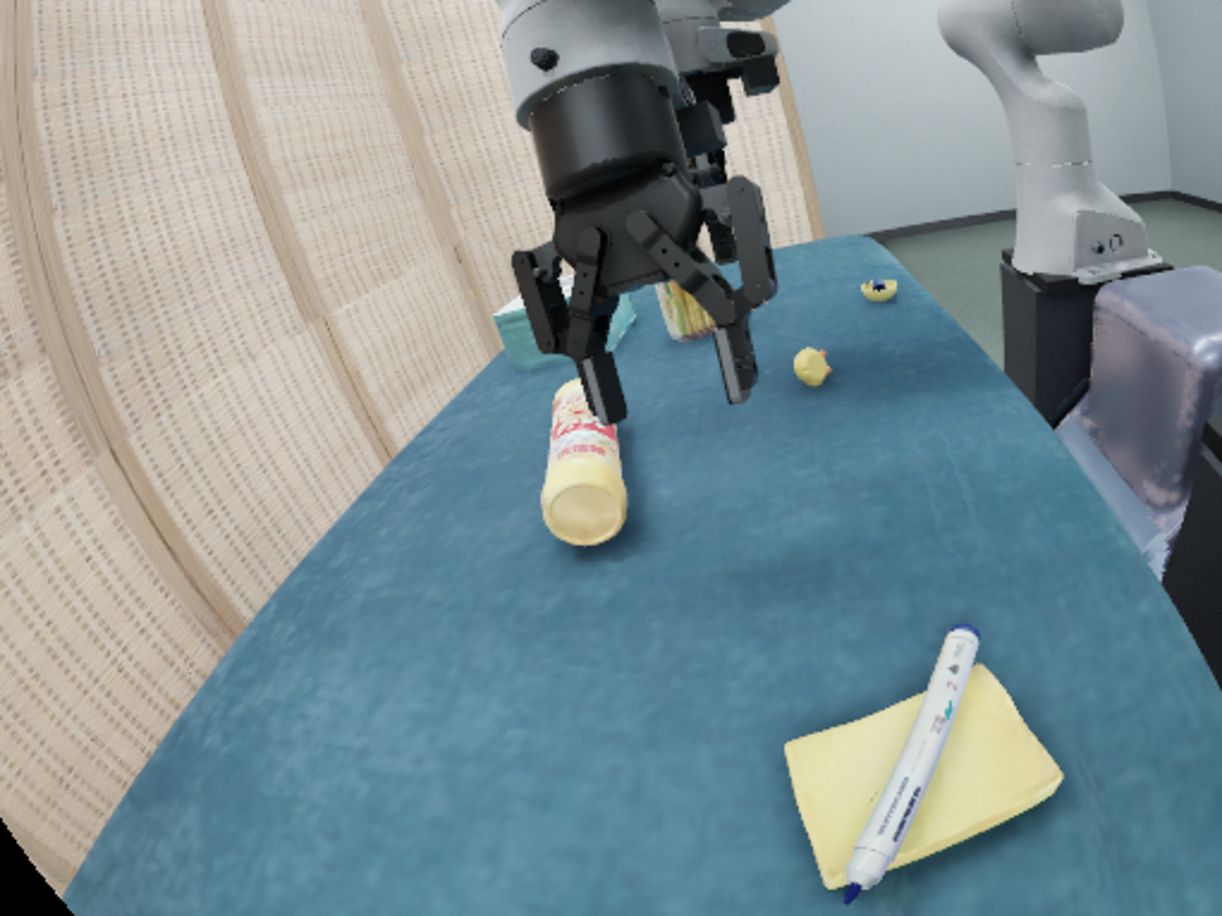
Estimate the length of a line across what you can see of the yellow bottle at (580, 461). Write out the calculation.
Physical span ≈ 5.2 cm
Endpoints: (547, 461), (618, 461)
Apparent span = 618 - 547 = 71 px
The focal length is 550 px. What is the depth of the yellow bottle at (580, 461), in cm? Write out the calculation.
Distance = focal length × physical span / apparent span = 550 × 5.2 / 71 = 40.3 cm
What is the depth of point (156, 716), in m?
0.369
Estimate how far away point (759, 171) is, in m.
1.387
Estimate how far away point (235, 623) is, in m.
0.527
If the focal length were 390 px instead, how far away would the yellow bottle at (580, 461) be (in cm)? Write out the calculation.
Distance = focal length × physical span / apparent span = 390 × 5.2 / 71 = 28.6 cm
